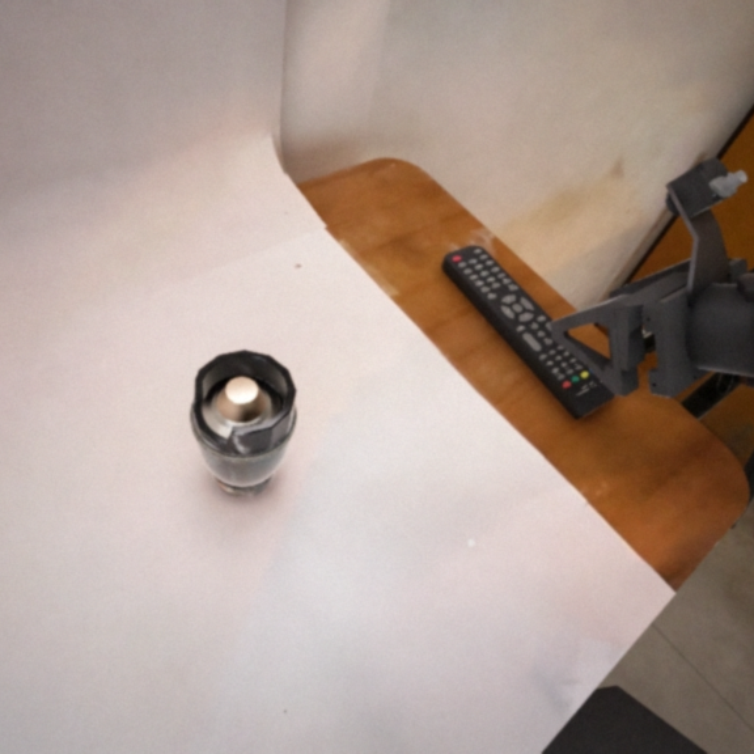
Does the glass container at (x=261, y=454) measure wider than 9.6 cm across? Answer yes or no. No
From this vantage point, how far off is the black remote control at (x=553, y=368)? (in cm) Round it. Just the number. 50
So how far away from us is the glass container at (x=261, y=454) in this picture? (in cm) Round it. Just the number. 34
